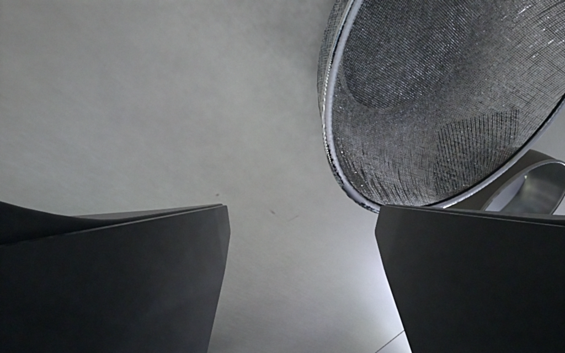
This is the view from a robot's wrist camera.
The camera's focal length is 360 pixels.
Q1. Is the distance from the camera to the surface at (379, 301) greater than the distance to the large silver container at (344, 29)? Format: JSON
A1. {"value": true}

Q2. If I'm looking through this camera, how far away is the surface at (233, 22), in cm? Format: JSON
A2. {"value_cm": 22}

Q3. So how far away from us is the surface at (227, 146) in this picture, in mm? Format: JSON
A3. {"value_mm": 268}

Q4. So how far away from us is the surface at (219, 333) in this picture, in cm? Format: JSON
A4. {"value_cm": 40}

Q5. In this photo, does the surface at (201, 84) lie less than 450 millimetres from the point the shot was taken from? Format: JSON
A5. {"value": true}

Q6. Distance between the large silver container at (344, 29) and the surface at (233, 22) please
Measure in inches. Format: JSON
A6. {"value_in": 3}

